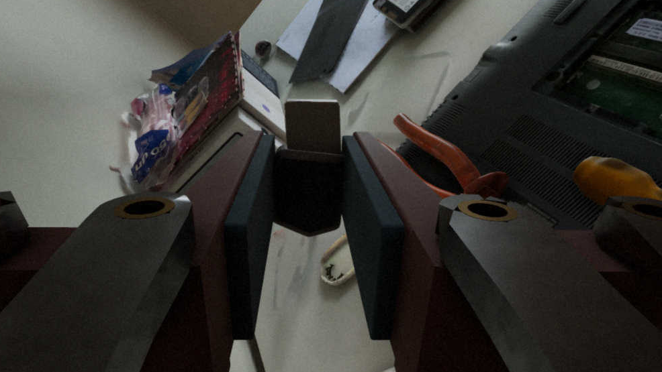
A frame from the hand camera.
Counting only the direction the gripper points, the orange handled pliers @ column 500, row 181 is ahead of the jaw tips by 0.151 meters.
You point straight at the orange handled pliers @ column 500, row 181 after moving 0.133 meters right and 0.053 meters down.
